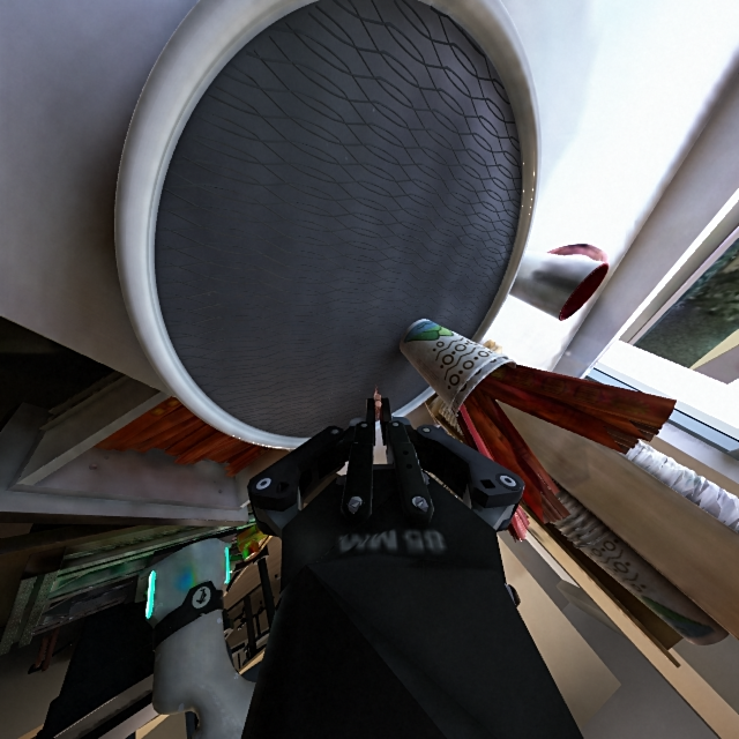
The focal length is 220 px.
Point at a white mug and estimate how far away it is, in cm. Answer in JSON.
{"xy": [564, 276], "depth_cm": 31.0}
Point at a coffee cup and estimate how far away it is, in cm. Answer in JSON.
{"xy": [460, 356], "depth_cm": 23.2}
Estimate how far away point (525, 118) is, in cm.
19.6
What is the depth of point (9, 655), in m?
0.48
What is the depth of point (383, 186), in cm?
17.5
